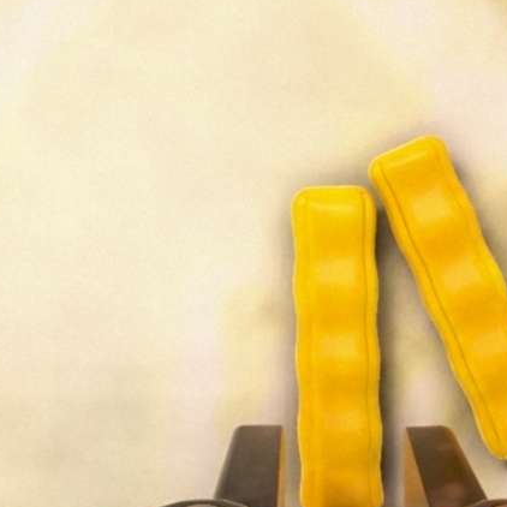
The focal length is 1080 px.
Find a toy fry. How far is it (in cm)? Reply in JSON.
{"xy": [340, 418], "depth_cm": 16.9}
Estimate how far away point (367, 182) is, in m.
0.177
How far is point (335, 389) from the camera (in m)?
0.168
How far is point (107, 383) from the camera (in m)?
0.178
